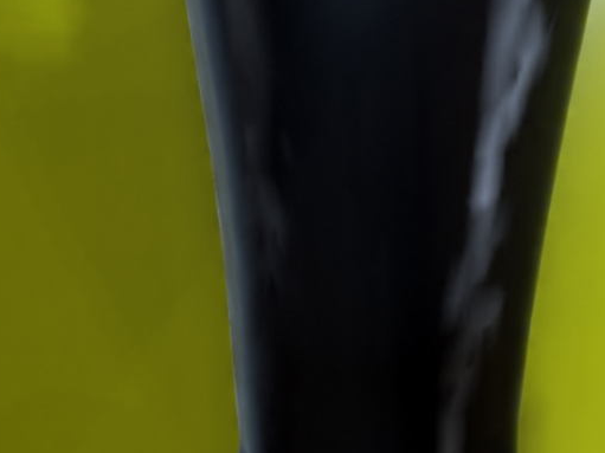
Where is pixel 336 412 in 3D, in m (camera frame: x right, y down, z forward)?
(0.002, 0.010, 0.082)

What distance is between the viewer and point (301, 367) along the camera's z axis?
8.1 cm

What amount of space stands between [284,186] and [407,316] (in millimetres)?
11

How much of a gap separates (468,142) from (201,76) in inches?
0.55

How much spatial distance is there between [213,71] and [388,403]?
0.073ft

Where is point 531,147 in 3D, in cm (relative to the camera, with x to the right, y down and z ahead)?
(1.2, -0.4, 7.7)

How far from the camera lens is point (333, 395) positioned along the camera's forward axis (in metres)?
0.082

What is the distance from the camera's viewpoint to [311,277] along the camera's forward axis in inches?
3.04

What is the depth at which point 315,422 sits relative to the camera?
8.3cm

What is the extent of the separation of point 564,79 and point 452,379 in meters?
0.018

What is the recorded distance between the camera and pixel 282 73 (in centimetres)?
7.1

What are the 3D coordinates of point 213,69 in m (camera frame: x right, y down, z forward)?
(-0.004, -0.008, 0.073)

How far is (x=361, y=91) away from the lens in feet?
0.233

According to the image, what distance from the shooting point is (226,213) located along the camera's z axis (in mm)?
78

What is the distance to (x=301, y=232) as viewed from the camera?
76 millimetres

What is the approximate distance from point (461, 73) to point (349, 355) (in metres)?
0.018

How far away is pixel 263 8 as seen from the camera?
6.9 centimetres
